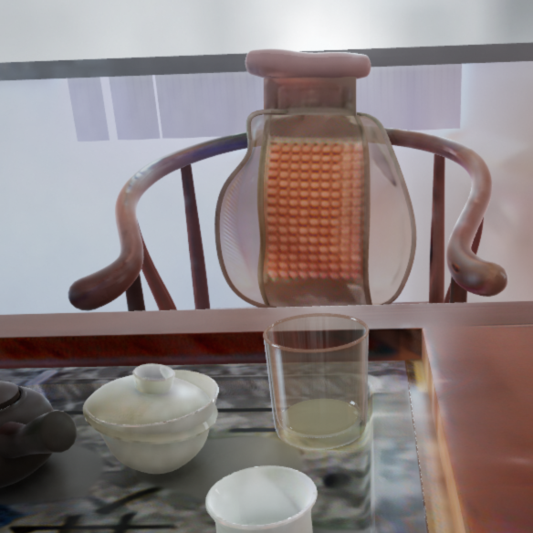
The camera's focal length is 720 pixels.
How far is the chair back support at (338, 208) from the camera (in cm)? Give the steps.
Physical size ≈ 39.5 cm
Edge pixels: (215, 208), (413, 208)
Size in the image = 413 − 215 = 198 px
Distance = focal length × physical size / size in the image = 720 × 39.5 / 198 = 143.6 cm
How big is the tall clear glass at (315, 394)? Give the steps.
Physical size ≈ 11.1 cm
Edge pixels: (315, 313), (315, 449)
Size in the image = 449 − 313 = 136 px
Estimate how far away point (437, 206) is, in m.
1.472
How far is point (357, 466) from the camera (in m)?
0.513
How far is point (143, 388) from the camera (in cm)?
49.3
